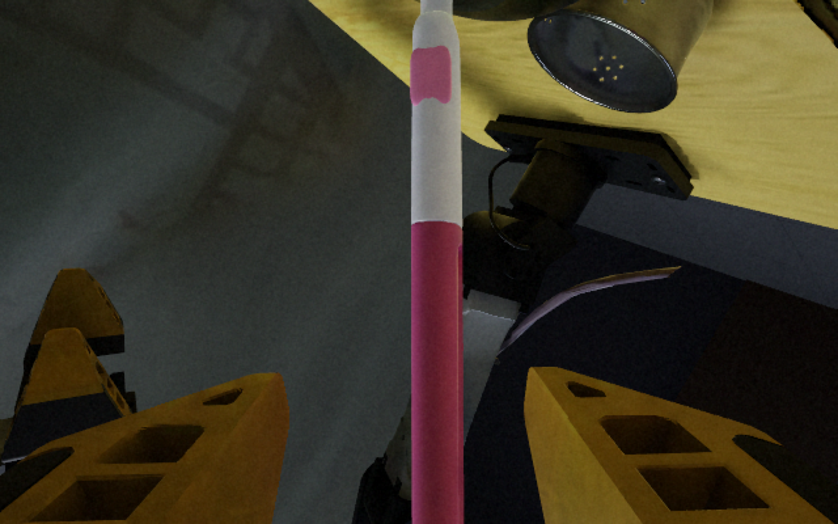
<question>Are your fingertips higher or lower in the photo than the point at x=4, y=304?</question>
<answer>Lower.</answer>
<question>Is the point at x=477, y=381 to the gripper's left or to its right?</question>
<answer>Right.</answer>
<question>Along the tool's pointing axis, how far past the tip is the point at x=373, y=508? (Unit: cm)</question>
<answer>Around 20.0 centimetres.</answer>
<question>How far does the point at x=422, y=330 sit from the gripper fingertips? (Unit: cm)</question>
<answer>Around 1.6 centimetres.</answer>
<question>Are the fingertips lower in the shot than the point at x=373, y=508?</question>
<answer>No.</answer>
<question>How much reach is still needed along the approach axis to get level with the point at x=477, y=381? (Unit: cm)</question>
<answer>Around 24.5 centimetres.</answer>
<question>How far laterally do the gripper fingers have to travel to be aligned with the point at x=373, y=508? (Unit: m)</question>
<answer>0.035 metres to the left.</answer>
